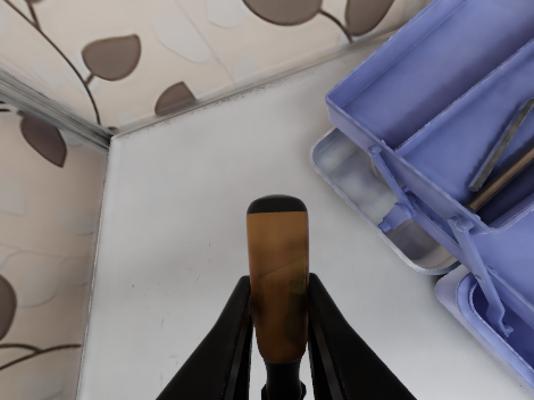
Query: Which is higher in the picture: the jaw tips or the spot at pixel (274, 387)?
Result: the jaw tips
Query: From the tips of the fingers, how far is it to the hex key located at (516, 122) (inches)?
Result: approximately 6.3 in
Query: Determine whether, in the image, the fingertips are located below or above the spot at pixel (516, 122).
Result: below
